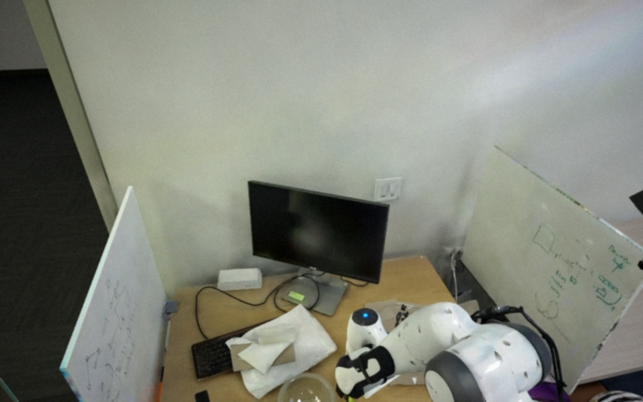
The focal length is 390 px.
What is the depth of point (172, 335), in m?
1.488
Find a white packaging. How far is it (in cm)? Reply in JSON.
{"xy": [312, 333], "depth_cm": 144.4}
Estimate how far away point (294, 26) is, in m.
1.271
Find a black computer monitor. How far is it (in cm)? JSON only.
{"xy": [300, 227], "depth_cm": 147.1}
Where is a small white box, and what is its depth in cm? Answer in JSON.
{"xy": [244, 282], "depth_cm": 165.5}
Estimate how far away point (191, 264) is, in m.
1.723
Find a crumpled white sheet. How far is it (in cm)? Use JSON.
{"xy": [264, 355], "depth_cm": 135.9}
